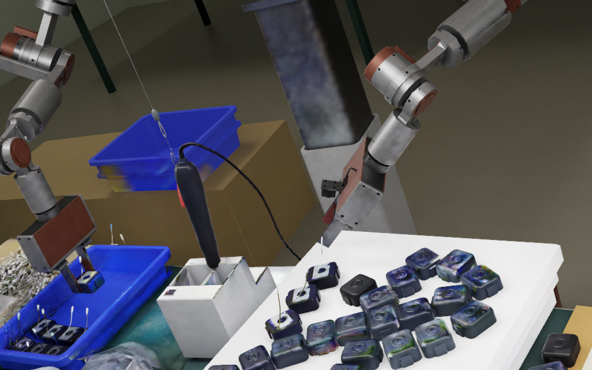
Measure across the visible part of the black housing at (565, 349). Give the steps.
True size ≈ 5.1 cm
Opposite edges: (544, 346), (579, 352)
Size in pixels = √((579 − 544)² + (352 − 346)²) = 36 px
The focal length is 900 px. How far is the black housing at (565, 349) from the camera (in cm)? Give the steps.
Distance = focal length × true size ÷ size in pixels = 900 × 5.1 ÷ 36 = 127.5 cm
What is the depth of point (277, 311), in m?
1.540
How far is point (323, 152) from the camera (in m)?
1.886
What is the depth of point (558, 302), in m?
2.279
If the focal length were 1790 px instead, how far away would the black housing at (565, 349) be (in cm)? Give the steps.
Distance = focal length × true size ÷ size in pixels = 1790 × 5.1 ÷ 36 = 253.6 cm
